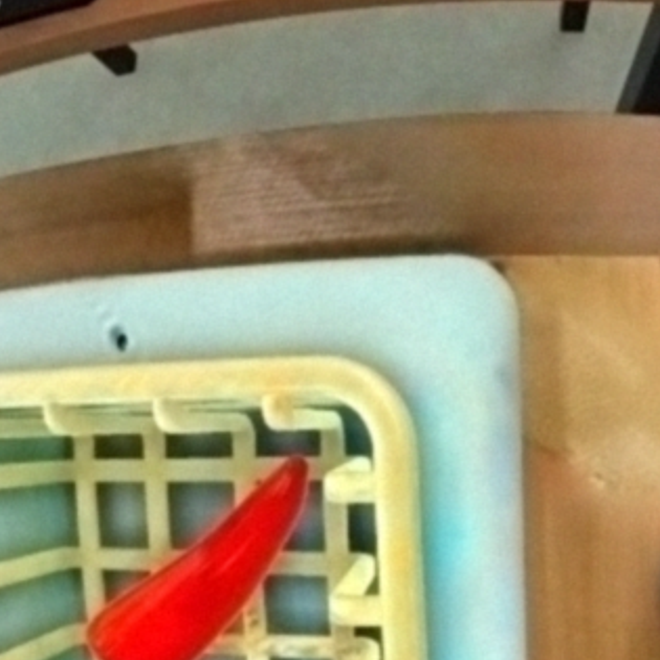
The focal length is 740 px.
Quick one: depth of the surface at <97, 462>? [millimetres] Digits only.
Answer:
214
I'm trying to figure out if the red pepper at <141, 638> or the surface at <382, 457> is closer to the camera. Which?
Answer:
surface at <382, 457>
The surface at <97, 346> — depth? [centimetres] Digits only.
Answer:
16.9
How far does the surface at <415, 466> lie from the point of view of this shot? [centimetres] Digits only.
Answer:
14.4
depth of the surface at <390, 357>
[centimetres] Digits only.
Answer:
15.2
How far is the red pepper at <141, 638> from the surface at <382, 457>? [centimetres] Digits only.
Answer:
8.8
